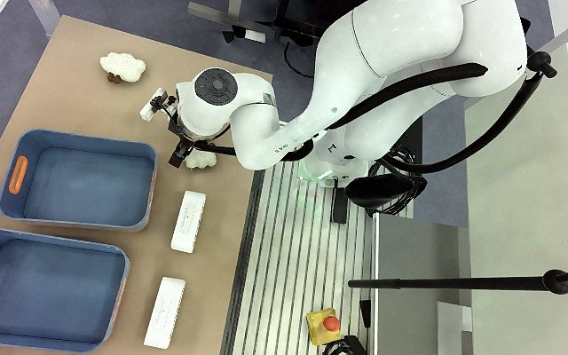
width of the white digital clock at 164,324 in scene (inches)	1.9
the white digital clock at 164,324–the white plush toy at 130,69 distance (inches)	25.0
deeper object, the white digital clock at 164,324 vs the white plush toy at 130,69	white plush toy
